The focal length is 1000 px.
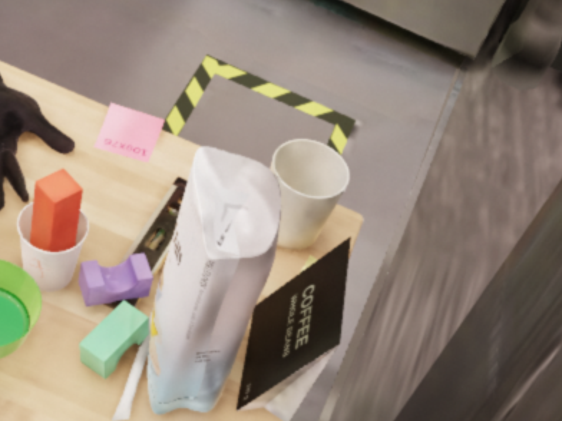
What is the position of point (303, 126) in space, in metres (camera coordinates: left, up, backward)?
(-0.066, 0.249, -2.977)

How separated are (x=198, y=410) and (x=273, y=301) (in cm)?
16.4

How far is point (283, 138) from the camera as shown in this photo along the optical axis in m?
2.923

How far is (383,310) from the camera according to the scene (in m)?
2.607

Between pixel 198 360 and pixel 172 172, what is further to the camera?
pixel 172 172

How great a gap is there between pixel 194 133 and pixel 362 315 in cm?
71.9

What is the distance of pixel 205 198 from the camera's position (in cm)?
94.5

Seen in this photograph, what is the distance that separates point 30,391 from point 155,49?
6.761ft

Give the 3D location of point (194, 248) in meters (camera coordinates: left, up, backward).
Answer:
(0.082, -0.036, -0.952)

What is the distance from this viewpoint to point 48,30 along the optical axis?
9.695ft

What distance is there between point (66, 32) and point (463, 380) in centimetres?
190.4

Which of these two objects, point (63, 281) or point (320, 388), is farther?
point (320, 388)

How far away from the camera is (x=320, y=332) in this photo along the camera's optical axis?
107.6 cm

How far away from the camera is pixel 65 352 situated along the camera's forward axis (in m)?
1.123

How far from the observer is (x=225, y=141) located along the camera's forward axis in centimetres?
285.5

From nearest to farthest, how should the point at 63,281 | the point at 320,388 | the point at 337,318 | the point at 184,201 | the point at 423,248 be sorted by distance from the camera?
the point at 184,201 < the point at 337,318 < the point at 63,281 < the point at 320,388 < the point at 423,248

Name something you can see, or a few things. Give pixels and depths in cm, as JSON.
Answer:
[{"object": "pink paper", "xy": [126, 126], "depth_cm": 136.3}, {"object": "black packet", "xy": [294, 312], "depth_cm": 114.1}, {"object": "green block", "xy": [105, 347], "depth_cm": 109.2}]

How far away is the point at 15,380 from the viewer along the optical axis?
1087 millimetres
